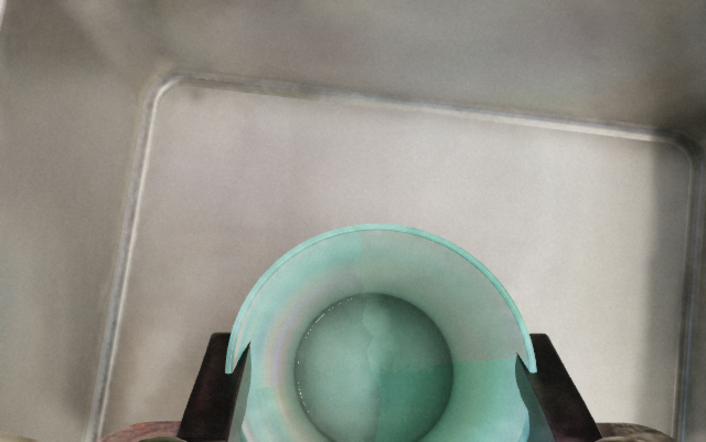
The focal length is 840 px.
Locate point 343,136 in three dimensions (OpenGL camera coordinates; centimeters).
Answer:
(-0.2, 2.2, -21.5)

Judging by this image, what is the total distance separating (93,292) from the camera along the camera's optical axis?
0.644 ft

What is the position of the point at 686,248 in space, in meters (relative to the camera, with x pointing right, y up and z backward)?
(0.084, -0.007, -0.211)

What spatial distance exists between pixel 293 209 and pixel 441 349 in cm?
5.1

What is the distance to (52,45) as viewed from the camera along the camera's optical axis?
167 mm

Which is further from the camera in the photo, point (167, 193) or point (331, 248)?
point (167, 193)

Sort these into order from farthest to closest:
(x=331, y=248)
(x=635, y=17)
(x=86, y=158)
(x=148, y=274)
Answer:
(x=148, y=274) > (x=86, y=158) > (x=635, y=17) > (x=331, y=248)

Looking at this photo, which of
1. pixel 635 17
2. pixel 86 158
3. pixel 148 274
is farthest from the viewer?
pixel 148 274

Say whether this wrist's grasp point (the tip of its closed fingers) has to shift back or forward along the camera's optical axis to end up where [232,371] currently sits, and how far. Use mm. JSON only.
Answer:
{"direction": "back", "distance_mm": 21}

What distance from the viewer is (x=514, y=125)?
21.6 centimetres

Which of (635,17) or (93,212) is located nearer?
(635,17)

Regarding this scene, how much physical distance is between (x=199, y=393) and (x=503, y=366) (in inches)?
2.12

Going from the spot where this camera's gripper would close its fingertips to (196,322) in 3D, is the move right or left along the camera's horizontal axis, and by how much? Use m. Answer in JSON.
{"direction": "left", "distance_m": 0.043}

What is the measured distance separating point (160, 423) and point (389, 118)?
0.12m

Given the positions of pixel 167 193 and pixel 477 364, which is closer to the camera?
pixel 477 364

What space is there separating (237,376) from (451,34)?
91 millimetres

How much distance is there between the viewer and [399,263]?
0.16 metres

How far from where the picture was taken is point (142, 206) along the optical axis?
8.36 inches

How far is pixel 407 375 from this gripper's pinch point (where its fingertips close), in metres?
0.04

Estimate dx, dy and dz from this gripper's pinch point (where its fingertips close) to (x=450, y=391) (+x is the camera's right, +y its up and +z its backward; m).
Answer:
(0.018, -0.013, -0.042)

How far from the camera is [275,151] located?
0.21m

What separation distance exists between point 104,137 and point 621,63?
11.7 centimetres

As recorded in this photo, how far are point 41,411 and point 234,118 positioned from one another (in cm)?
8.4

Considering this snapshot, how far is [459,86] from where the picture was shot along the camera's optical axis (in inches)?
8.09

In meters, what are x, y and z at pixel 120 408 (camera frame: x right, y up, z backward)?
(-0.056, -0.045, -0.205)

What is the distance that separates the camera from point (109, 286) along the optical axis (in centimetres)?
20.5

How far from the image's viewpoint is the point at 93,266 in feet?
0.64
